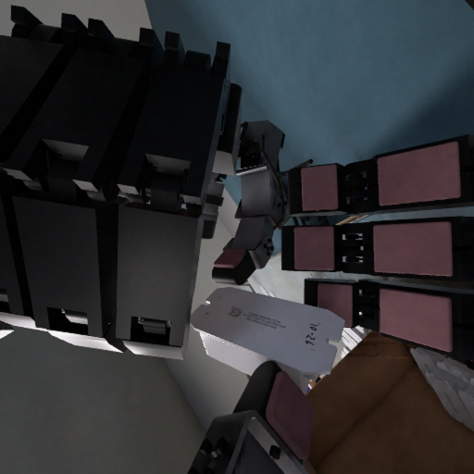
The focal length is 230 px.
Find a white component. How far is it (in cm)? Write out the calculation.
Location: (268, 330)
Edges: (195, 309), (335, 358)
Size in the image = sqrt((335 - 195)^2 + (358 - 309)^2) = 148 px
Physical size ≈ 8.3 cm
Depth = focal length * physical size / size in the image = 230 * 8.3 / 148 = 12.9 cm
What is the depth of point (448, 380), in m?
0.32
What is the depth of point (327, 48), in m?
1.05
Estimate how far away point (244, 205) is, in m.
0.23
